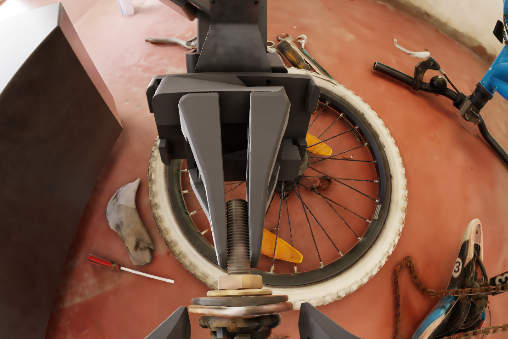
the rusty bike chain at (489, 287) L-R distance from jaws - Right: 29.1 cm.
the dirty rag at (120, 220) horizontal side vs hand - Left.
approach-axis distance from the jaw tips to the rusty bike chain at (489, 287) - 5.6 cm.
the dirty rag at (120, 220) ahead of fingertips along the approach axis - 22.4 cm.
lateral correction for the point at (346, 309) - Right.
jaw tip to the point at (327, 268) distance - 22.0 cm.
